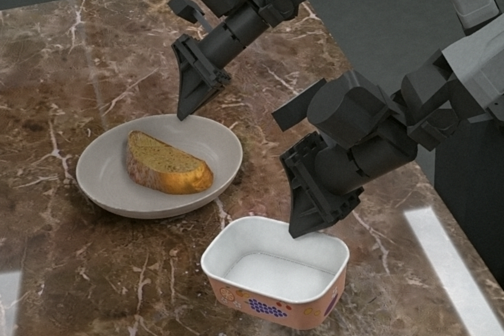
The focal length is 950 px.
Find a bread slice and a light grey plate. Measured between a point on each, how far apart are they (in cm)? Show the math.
Bread slice: pixel (152, 160), depth ~ 141.6 cm
Light grey plate: pixel (115, 193), depth ~ 141.0 cm
Offset in the image plane ~ 7.5 cm
Depth offset = 141.6 - 141.0 = 0.6 cm
Straight-line distance = sqrt(offset in the image plane**2 + depth offset**2) = sqrt(7.5**2 + 0.6**2) = 7.5 cm
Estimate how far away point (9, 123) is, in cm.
162.1
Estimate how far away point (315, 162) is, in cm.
107.7
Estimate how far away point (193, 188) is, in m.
1.386
